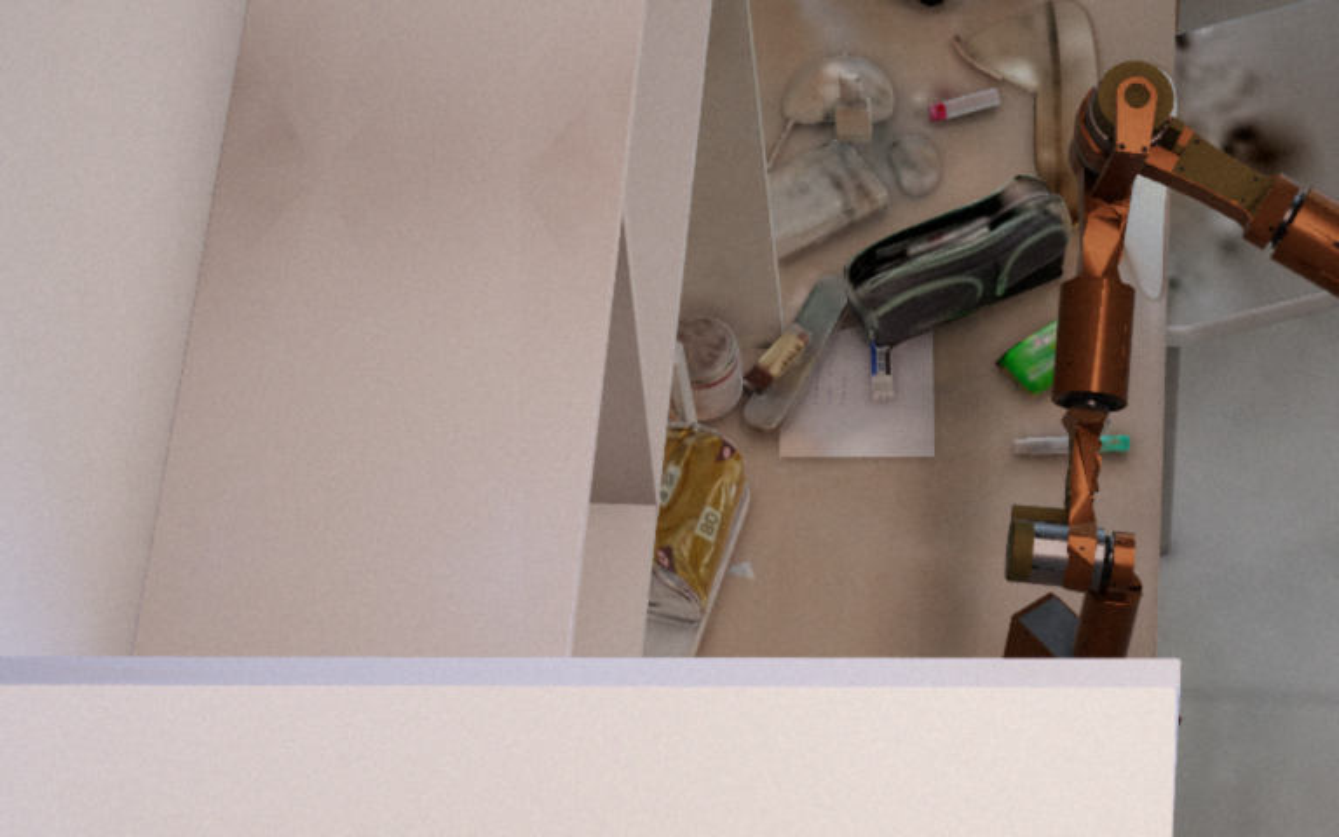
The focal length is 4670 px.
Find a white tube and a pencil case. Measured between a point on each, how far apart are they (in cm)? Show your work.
White tube: pixel (977, 102), depth ≈ 440.9 cm
Pencil case: pixel (940, 274), depth ≈ 420.8 cm
Gap in the image plane ≈ 17.6 cm
Depth gap = 440.9 − 420.8 = 20.1 cm
Total distance = √(gap in the image plane² + depth gap²) = √(17.6² + 20.1²) = 26.7 cm
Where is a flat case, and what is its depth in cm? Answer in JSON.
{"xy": [829, 314], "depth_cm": 427.7}
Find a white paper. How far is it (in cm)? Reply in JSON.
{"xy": [876, 424], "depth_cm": 421.9}
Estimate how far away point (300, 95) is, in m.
3.168
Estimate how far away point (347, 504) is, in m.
2.972
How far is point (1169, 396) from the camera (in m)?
4.767
